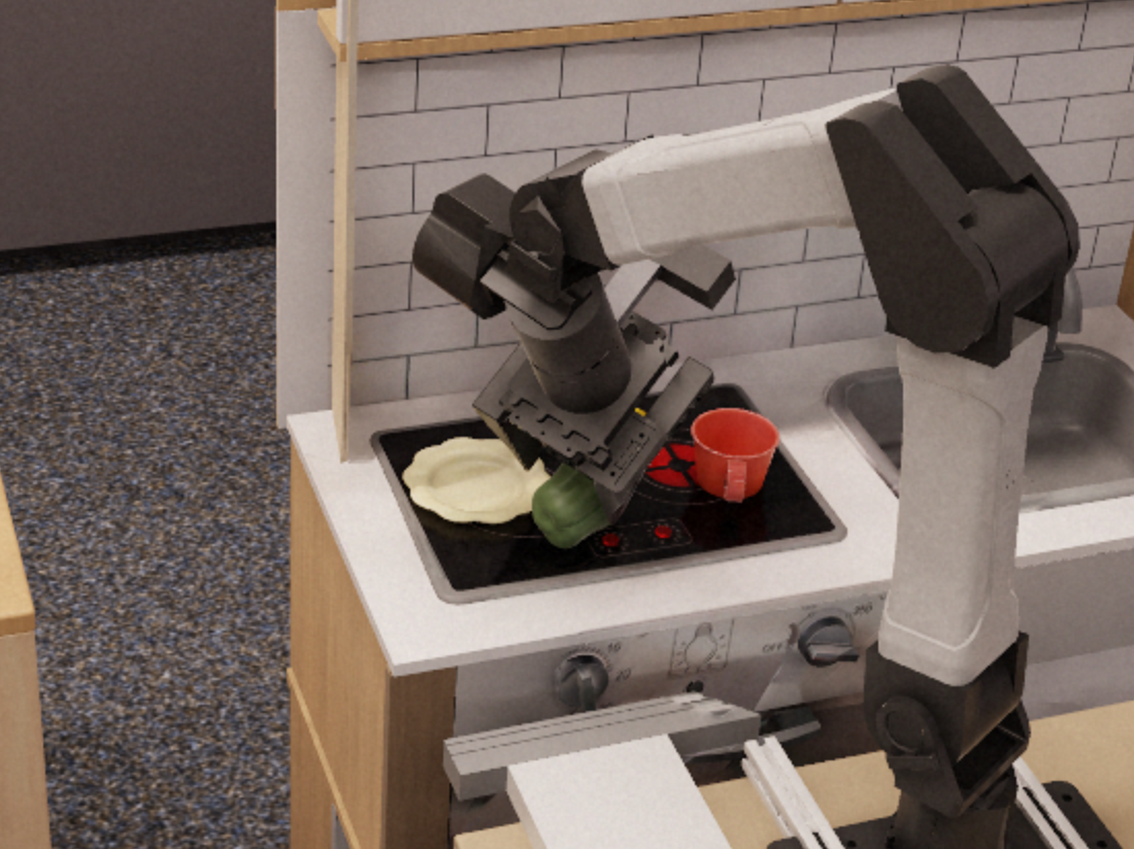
Is the red cup at (730,435)'s width under 0.02 metres? Return a boolean.
False
Tell me the distance from the viewpoint to the oven knob at (829,650). Give it in m. A rough figure will do.
1.5 metres.
Depth to the red cup at (730,435), please. Give it in m. A rough figure will do.
1.6 metres.
